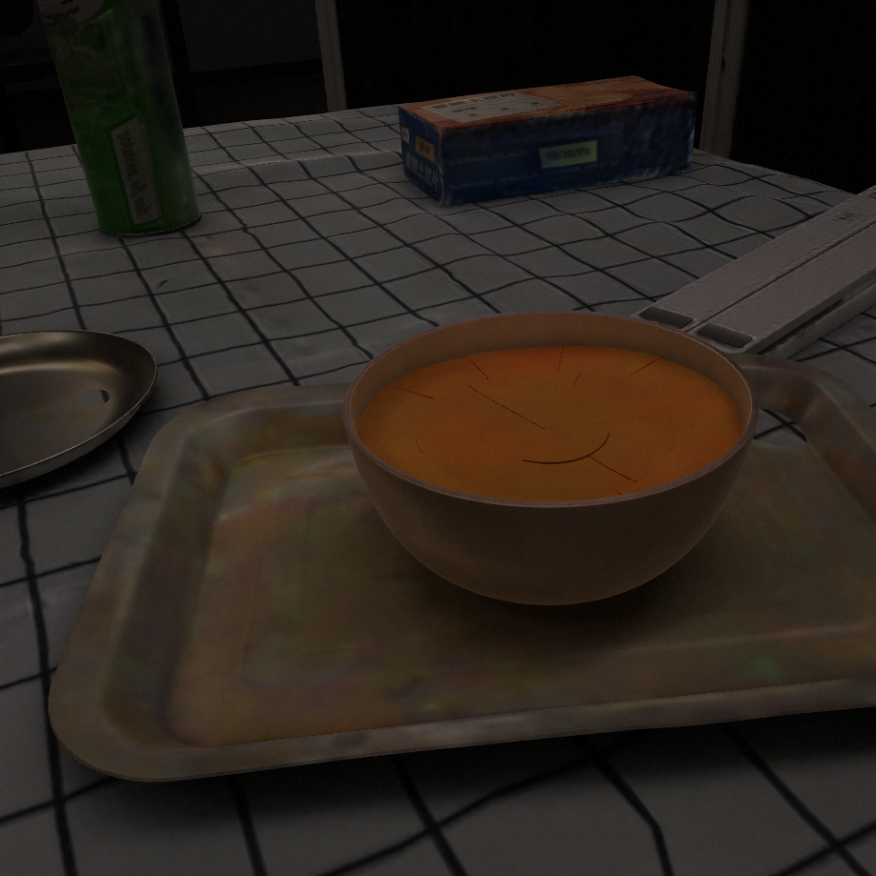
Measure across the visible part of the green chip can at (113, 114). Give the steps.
Real size ~ 6.4 cm
Endpoints: (71, 124), (177, 101)
Apparent size = sqrt((177 - 71)**2 + (124 - 101)**2) = 108 px
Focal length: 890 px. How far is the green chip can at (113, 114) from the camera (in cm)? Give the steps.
Distance = focal length * real size / apparent size = 890 * 6.4 / 108 = 52.7 cm
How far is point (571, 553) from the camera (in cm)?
21.7
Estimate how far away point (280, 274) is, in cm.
51.6
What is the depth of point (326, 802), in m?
0.212
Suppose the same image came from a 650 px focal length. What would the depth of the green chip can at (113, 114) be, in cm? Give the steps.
Distance = focal length * real size / apparent size = 650 * 6.4 / 108 = 38.5 cm
